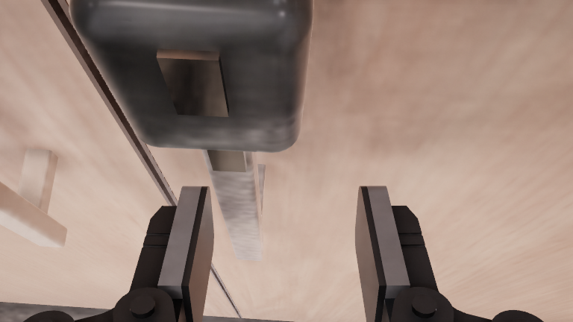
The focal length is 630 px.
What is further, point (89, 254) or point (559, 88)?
point (89, 254)

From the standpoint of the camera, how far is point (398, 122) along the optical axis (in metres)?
0.16

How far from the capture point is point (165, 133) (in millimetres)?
83

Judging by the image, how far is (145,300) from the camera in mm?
126

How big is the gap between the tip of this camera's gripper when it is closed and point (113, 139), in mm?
58

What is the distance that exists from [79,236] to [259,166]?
0.17 metres

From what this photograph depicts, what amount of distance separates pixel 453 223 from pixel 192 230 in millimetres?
138

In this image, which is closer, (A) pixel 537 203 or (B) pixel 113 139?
(B) pixel 113 139

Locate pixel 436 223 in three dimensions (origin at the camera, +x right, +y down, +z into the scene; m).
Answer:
(0.061, 0.026, 0.253)

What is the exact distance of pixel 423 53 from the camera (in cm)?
12.3

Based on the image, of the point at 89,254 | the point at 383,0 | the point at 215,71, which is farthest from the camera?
the point at 89,254

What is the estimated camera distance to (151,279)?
0.457ft

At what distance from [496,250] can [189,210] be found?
191 millimetres

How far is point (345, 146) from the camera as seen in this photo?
0.576ft

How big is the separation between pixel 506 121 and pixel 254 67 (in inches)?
4.15

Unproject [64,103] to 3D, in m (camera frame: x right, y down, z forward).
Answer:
(-0.056, -0.015, 0.159)

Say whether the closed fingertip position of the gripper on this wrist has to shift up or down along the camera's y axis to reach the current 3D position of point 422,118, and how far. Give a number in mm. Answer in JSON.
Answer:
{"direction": "up", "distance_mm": 27}

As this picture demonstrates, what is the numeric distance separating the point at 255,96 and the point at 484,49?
67 mm

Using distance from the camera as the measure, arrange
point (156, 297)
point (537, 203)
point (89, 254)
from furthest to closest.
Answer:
point (89, 254)
point (537, 203)
point (156, 297)

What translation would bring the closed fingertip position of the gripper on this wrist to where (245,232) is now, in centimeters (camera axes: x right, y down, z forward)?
(-1.0, 0.2, 0.5)

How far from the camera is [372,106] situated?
0.15 m

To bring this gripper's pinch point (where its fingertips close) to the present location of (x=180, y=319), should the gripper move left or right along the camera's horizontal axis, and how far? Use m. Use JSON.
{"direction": "left", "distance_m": 0.022}

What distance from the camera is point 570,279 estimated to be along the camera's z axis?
357mm

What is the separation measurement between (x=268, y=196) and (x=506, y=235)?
0.352 feet

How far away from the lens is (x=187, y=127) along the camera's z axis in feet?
0.26

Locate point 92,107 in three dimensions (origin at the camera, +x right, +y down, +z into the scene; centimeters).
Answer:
(-5.0, -1.4, 16.1)
